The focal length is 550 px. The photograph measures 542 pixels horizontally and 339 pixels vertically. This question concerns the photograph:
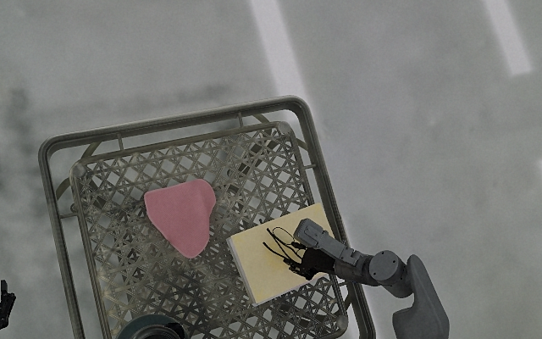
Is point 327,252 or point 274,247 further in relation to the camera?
point 274,247

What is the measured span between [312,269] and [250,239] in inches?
6.02

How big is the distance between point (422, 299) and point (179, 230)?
0.532m

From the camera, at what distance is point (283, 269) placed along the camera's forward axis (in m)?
1.209

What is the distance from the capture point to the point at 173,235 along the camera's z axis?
1.200 meters

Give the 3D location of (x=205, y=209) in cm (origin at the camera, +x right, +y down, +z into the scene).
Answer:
(-14.1, 8.6, 118.5)

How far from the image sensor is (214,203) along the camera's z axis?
1234mm

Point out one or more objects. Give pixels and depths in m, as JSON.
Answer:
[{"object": "black framed eyeglasses", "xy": [278, 235], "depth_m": 1.196}, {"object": "pink cloth", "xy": [192, 206], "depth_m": 1.187}]

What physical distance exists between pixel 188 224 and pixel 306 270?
0.273m

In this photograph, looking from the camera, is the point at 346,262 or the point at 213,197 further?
the point at 213,197

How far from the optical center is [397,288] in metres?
0.979

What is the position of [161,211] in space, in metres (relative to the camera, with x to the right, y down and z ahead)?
(-0.240, 0.092, 1.206)

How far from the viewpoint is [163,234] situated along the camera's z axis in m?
1.196

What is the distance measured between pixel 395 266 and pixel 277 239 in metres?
0.318

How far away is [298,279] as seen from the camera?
121.4cm

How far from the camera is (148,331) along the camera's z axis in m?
0.939

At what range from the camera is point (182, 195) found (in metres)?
1.206

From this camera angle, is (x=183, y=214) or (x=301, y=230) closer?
(x=301, y=230)
